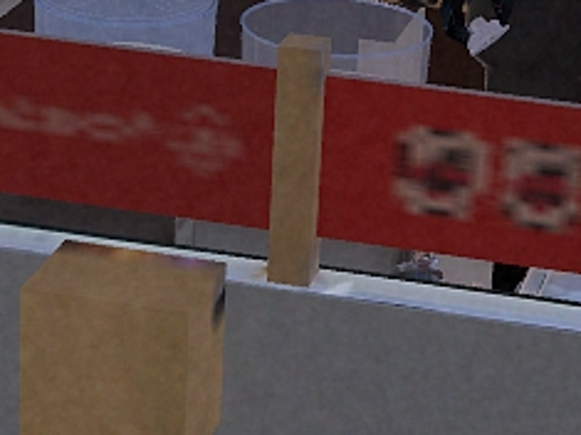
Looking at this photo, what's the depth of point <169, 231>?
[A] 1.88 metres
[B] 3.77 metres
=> [B]
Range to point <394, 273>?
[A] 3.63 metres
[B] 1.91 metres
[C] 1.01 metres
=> [A]
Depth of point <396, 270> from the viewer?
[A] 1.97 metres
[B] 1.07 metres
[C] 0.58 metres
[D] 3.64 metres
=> [D]
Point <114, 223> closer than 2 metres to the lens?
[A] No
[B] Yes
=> [A]
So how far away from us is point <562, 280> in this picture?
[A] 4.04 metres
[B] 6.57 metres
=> [A]
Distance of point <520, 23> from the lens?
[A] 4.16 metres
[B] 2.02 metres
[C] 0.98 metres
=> [A]
